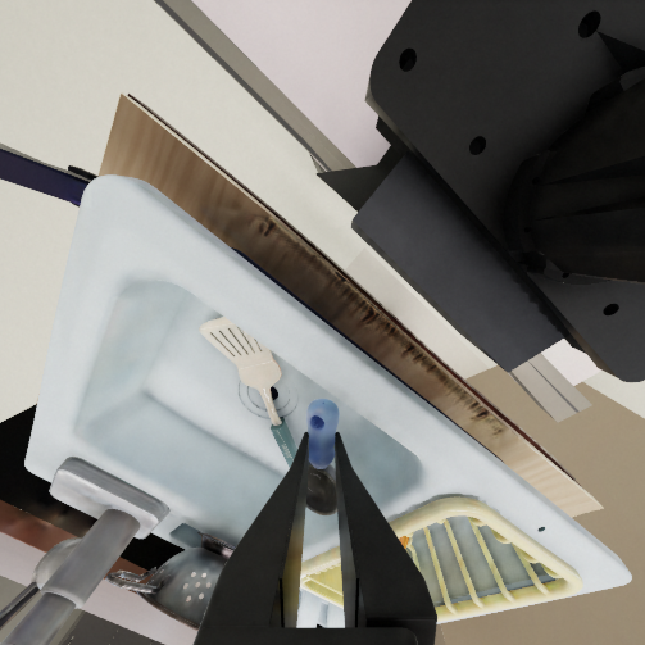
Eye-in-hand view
So how far away from us is the yellow dish drainer @ [489, 516] in this picture?

The camera is 115 millimetres from the yellow dish drainer @ [489, 516].

depth of the beige spatula @ [253, 362] relative to the surface at [508, 94], how much more

It's 101 millimetres deeper.

What is the depth value of the surface at [396, 83]?

Its depth is about 77 millimetres.

which of the surface at [468, 295] and the surface at [125, 435] does the camera see from farther away

The surface at [125, 435], it's more distant.

Is the camera more than 200 millimetres away from the surface at [516, 240]?

No.

Which object lies further away from the lens, the surface at [178, 432] or the surface at [316, 458]?

Looks like the surface at [178, 432].

Distance, the beige spatula @ [253, 362] to the yellow dish drainer @ [489, 516]?

Roughly 184 millimetres.

